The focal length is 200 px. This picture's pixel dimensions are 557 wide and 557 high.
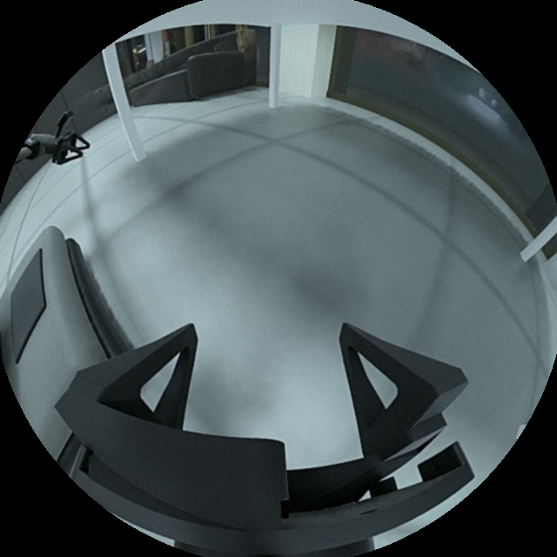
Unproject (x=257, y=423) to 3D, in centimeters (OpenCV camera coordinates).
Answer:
(-3.6, 24.3, 27.1)

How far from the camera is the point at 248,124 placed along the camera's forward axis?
861mm

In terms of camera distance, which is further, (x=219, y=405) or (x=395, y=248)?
(x=395, y=248)

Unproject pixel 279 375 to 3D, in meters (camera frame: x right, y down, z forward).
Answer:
(0.002, 0.167, 0.314)

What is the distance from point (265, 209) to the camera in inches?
19.81

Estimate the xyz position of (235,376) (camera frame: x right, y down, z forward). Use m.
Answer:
(-0.074, 0.169, 0.309)

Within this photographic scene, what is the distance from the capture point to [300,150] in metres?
0.696

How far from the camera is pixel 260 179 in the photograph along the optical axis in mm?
572

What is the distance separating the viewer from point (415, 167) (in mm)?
749

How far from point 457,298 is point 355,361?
0.545 metres

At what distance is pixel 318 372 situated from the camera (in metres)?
0.318

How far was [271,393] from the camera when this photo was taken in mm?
298

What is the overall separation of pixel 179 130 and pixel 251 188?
881mm

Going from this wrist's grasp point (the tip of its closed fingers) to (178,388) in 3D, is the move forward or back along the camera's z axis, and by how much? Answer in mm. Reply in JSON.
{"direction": "back", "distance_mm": 31}

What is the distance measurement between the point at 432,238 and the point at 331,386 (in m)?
0.550

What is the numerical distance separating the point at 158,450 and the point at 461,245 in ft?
2.783

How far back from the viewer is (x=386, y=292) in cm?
39.7

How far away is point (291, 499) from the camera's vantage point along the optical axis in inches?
1.62

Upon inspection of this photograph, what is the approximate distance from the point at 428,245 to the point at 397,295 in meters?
0.245

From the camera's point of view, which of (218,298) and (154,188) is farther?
(154,188)

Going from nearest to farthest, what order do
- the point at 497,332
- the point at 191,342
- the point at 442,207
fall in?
the point at 191,342
the point at 497,332
the point at 442,207

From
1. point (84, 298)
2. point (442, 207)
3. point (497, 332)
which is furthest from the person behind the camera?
point (442, 207)

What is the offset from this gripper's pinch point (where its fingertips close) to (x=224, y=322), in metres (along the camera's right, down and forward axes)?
(-0.094, 0.050, 0.242)

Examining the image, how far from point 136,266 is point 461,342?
84.6 cm

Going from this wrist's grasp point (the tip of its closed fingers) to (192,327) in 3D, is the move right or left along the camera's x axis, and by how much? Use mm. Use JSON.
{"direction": "left", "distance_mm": 44}

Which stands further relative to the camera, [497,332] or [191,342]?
[497,332]

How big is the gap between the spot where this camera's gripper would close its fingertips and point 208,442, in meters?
0.084
